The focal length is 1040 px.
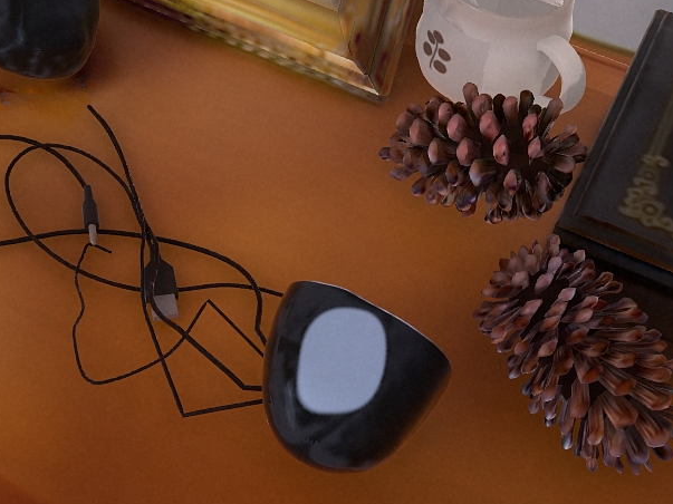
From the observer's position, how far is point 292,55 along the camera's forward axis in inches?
24.58

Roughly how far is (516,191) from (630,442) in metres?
0.133

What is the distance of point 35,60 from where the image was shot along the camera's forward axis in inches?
22.34

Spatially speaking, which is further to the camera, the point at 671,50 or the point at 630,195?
the point at 671,50

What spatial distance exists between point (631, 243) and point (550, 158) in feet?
0.199

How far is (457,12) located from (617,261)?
17.3 centimetres

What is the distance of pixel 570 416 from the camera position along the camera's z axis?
1.425 ft

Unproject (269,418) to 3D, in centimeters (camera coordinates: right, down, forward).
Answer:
(-2.7, 6.7, 41.9)

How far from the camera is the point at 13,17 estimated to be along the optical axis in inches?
22.04

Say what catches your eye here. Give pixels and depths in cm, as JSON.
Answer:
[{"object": "glossy black electronics", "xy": [323, 335], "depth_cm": 41.5}, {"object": "brown pine cone", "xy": [625, 393], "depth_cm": 42.1}]

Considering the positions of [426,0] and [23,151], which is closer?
[23,151]

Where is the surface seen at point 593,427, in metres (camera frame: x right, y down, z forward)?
(0.107, 0.074, 0.435)

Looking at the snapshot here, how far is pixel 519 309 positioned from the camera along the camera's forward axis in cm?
45.3

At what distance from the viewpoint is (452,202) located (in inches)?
21.87

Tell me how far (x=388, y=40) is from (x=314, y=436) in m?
0.274

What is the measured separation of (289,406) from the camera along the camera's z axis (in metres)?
0.409

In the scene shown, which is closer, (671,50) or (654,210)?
(654,210)

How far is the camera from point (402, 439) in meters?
0.421
